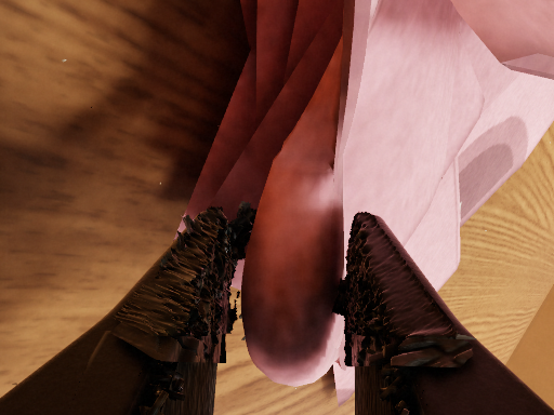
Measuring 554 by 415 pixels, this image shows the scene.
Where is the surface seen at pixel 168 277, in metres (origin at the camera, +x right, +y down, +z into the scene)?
(-0.013, 0.008, 0.075)

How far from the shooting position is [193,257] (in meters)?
0.08

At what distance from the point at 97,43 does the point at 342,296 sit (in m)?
0.06

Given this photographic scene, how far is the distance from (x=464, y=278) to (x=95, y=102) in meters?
0.34

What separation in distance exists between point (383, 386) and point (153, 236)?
86 mm

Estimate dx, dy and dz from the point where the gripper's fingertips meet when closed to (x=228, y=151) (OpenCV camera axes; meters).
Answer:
(-0.012, -0.016, 0.025)

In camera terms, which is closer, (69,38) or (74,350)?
(74,350)

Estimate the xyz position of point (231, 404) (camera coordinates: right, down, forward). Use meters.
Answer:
(-0.016, 0.069, 0.220)

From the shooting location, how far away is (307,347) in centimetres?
9.8

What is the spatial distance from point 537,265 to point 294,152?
0.60m

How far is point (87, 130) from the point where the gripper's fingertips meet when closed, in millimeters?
42

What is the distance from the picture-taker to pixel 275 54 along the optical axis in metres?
0.12

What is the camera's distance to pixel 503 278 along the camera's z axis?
522mm

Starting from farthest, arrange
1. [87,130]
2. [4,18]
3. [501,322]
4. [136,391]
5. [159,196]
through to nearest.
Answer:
1. [501,322]
2. [159,196]
3. [87,130]
4. [4,18]
5. [136,391]

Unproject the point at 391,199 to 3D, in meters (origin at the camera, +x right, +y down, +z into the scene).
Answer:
(0.024, -0.002, 0.134)

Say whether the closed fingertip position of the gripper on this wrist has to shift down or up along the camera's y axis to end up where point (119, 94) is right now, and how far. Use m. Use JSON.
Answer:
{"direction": "up", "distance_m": 0.025}

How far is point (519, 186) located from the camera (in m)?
0.40

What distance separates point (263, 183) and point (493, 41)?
0.05 m

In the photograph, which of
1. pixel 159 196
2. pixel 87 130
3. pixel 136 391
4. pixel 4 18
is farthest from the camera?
pixel 159 196

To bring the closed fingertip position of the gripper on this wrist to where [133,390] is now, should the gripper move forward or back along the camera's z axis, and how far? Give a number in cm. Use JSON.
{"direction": "back", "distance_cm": 4.7}

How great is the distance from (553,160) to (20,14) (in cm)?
42.3

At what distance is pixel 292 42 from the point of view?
117mm

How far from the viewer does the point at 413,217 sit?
0.15 metres

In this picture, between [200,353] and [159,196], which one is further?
[159,196]

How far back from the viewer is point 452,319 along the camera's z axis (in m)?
0.07

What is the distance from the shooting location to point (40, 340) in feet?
0.43

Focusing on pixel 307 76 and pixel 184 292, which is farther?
pixel 307 76
